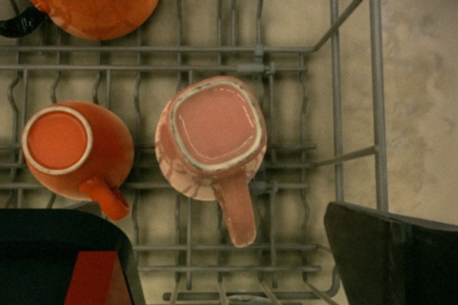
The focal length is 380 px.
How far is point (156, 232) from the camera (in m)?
0.276
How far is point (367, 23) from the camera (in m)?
0.291
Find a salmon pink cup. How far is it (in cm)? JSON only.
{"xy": [220, 163], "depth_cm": 17.7}
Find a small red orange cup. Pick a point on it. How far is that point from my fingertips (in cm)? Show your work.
Where the fingertips would meet: pixel (214, 195), depth ≈ 14.6 cm
Small red orange cup: pixel (52, 149), depth ≈ 21.1 cm
Ahead = object depth − fingertip depth = 21.1 − 14.6 = 6.5 cm
Right of the fingertips ≈ -8.8 cm
Down from the fingertips ≈ -2.1 cm
Distance = √(ahead² + right² + down²) = √(6.5² + (-8.8)² + (-2.1)²) = 11.1 cm
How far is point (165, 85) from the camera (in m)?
0.284
